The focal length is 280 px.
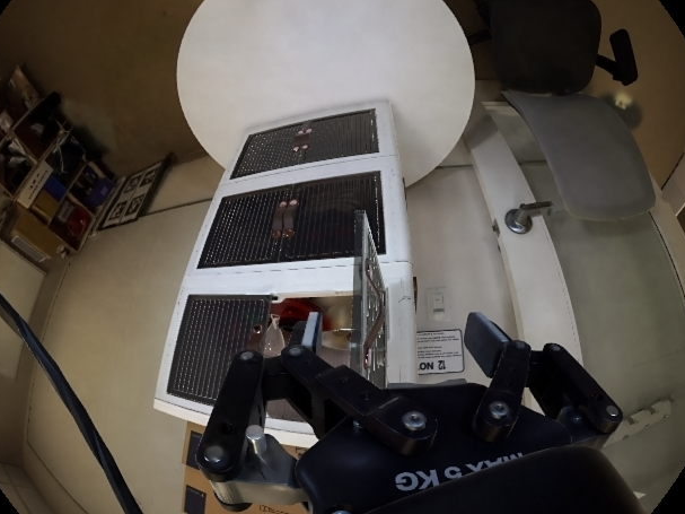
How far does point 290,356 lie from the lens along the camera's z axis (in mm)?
103

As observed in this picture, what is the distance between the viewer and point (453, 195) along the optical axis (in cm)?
102.5

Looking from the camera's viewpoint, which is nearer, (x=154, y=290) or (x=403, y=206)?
(x=403, y=206)

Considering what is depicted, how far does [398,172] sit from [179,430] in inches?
42.55

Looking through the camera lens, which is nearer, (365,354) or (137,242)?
(365,354)

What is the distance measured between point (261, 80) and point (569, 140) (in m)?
0.986

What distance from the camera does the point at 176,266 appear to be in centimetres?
116.7

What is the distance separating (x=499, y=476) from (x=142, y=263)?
5.341 ft

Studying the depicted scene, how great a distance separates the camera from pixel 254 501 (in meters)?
0.056

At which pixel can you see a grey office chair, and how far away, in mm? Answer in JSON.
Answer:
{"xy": [597, 173], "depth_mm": 613}

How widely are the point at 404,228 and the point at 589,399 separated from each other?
427 millimetres

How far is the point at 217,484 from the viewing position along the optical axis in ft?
0.168

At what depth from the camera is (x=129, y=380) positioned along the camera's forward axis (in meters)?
0.903

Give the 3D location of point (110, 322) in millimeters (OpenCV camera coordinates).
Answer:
(-1206, 349, 1094)

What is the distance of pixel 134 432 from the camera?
774 mm

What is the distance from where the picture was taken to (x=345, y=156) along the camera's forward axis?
613 mm

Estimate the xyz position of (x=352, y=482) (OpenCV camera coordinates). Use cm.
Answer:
(0.3, 5.3, 5.2)

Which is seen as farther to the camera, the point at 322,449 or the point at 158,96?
the point at 158,96
